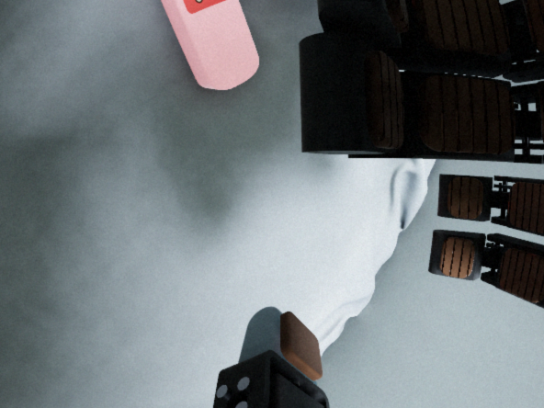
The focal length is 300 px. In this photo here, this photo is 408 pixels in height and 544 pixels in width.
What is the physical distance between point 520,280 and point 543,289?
0.012 metres

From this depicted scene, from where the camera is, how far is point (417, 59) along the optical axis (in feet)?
0.198

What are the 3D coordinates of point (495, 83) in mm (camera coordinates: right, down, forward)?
(52, -29, 54)

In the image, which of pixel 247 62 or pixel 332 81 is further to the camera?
pixel 247 62

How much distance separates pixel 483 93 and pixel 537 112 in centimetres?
1.8

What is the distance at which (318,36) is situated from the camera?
43 mm

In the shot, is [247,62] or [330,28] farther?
[247,62]

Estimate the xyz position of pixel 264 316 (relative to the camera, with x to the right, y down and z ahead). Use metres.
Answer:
(-0.003, 0.036, 0.093)

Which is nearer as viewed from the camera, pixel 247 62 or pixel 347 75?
pixel 347 75

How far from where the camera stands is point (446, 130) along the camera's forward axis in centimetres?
5.8

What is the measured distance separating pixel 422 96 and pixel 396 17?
21 millimetres

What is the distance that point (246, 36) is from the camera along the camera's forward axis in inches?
6.99

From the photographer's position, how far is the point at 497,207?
0.342 ft

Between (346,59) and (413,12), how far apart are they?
33 millimetres

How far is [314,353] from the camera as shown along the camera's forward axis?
8.6 centimetres

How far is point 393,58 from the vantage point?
6.1cm

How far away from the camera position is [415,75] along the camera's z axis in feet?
0.195

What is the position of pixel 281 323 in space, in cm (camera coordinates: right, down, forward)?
(0.3, 3.6, 8.6)

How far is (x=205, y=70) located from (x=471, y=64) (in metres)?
0.154

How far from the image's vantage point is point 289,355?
0.246 feet
